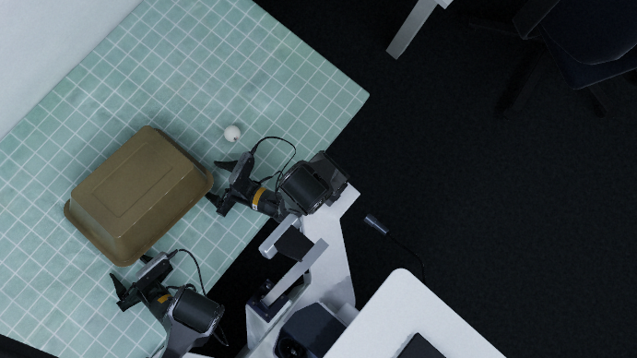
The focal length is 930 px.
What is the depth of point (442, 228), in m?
3.073
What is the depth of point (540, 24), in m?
2.881
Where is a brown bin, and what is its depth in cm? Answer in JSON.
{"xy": [146, 208], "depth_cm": 208.1}
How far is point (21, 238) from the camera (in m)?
2.152
